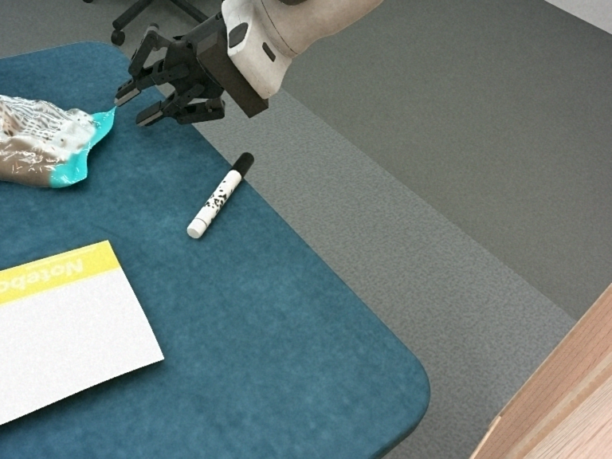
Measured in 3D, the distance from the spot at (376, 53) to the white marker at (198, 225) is 2.01 m.
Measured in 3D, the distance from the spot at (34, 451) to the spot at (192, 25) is 2.20 m.
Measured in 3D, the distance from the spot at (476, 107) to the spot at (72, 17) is 1.65 m.
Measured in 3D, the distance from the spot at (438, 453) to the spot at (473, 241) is 0.69 m.
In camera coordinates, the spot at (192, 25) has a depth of 2.35 m.
